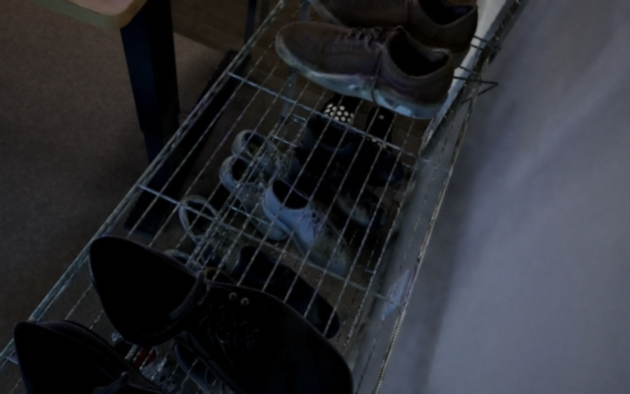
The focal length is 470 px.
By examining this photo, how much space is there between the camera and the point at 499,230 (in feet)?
1.820

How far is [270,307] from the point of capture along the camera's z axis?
0.509 metres

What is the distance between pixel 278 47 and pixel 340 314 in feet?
2.275

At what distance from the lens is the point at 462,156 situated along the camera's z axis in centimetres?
91.7

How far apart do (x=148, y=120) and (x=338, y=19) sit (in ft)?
1.480

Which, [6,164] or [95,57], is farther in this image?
[95,57]

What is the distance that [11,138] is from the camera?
1263mm

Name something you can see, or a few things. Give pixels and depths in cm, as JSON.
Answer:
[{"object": "black shoe", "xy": [177, 299], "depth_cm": 52.0}, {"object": "wire shoe rack", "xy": [403, 188], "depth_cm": 132.0}, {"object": "brown shoe", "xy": [382, 56], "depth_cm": 69.5}]

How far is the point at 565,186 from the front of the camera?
44.0cm

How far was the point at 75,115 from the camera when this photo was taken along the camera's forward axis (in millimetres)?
1333

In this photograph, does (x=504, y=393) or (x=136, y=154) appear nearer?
(x=504, y=393)

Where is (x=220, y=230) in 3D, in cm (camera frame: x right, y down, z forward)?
(-22.6, 8.1, 112.9)

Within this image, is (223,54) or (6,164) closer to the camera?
(6,164)

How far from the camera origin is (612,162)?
37.8 centimetres

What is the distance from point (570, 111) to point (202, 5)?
1.454 metres

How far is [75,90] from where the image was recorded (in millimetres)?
1376

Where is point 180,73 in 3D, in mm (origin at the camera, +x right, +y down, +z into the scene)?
(-422, -388, 1476)

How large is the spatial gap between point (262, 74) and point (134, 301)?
114.7 cm
